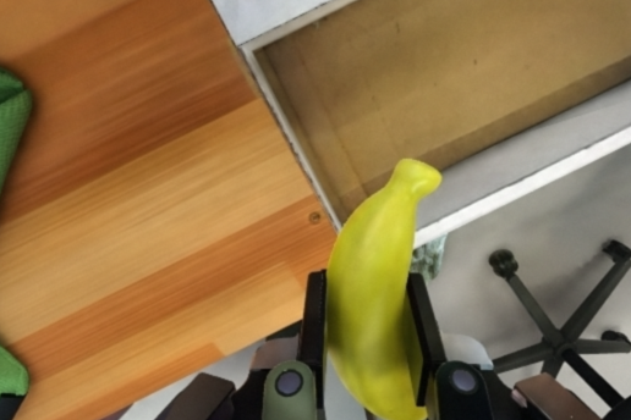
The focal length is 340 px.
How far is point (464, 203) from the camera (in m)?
0.239
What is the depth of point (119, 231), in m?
0.185
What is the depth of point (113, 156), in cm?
17.1
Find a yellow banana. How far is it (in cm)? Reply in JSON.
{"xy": [368, 277], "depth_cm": 10.3}
